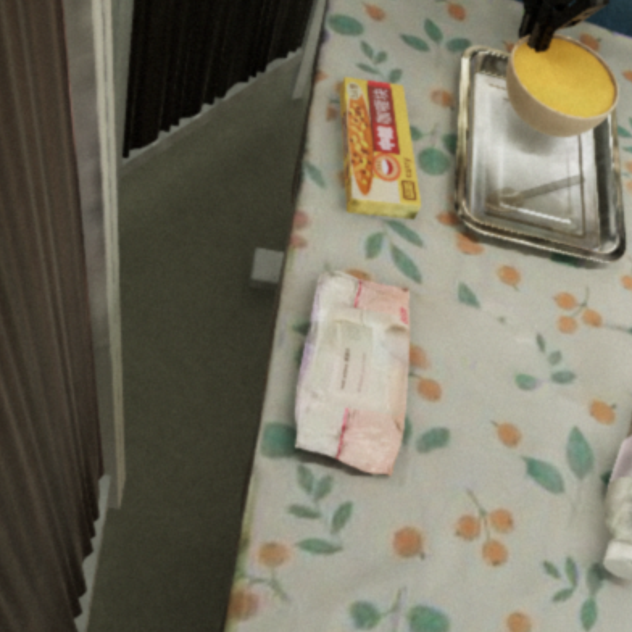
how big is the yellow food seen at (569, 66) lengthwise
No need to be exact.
3 inches.
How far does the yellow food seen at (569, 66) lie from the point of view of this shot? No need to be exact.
36 inches.
